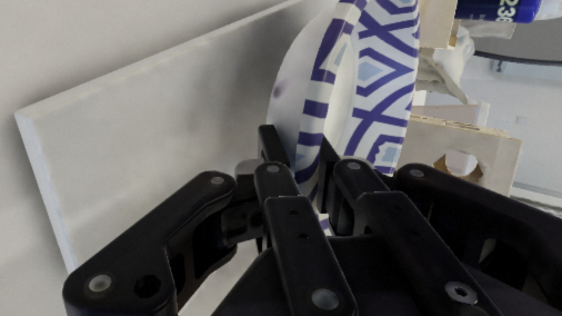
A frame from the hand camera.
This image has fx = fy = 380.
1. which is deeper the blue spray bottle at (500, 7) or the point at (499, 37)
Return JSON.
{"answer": "point at (499, 37)"}
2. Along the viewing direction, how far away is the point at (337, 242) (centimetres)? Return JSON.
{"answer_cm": 10.1}
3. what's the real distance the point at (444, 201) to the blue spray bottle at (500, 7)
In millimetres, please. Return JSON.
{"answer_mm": 468}
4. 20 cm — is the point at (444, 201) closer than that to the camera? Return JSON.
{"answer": true}
